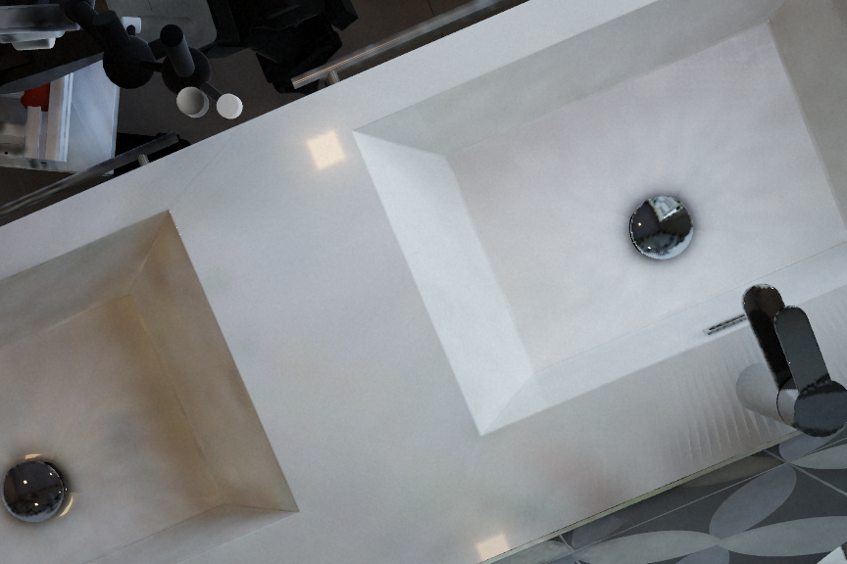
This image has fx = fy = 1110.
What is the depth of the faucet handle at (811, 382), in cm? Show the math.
Physical size ≈ 10.2 cm
Edge pixels: (809, 321), (813, 436)
Size in pixels = sqrt((813 - 809)^2 + (436 - 321)^2) = 115 px
Depth = focal length * physical size / size in pixels = 1110 * 10.2 / 115 = 98.5 cm
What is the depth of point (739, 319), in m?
1.112
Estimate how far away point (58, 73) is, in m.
1.024
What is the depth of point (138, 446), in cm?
122.8
